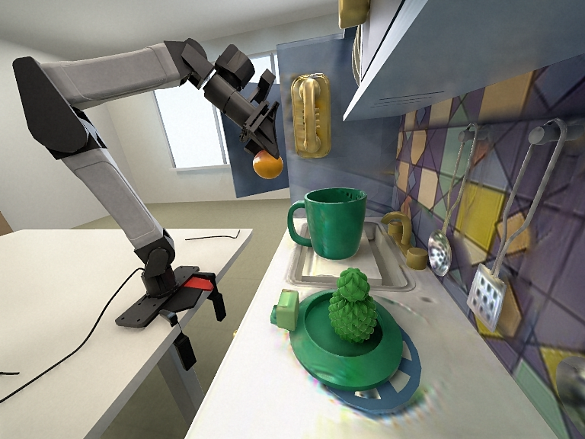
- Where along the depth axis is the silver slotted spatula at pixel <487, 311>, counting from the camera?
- 15 centimeters
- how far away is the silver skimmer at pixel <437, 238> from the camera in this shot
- 23 centimeters
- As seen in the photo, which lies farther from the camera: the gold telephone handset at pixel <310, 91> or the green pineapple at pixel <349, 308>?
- The gold telephone handset
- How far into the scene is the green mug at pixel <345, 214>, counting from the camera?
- 28 centimeters
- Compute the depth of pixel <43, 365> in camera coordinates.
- 36 centimeters
